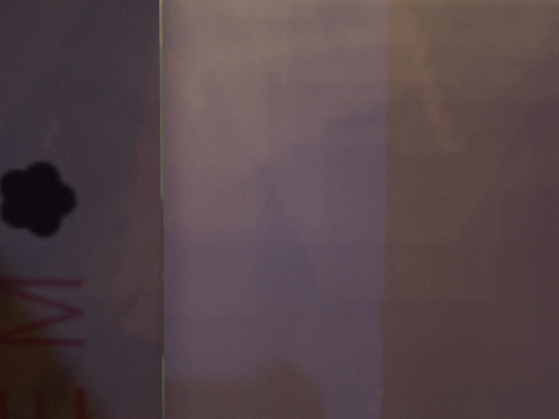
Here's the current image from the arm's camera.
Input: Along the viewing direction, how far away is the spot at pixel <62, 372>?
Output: 6.7cm.
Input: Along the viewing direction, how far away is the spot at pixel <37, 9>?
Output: 6.3cm.
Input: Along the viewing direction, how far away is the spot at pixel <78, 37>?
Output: 6.4cm.
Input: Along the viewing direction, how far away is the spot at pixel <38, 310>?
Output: 6.7cm.
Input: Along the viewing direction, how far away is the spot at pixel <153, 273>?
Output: 6.5cm.
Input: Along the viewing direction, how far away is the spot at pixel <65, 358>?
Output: 6.7cm.
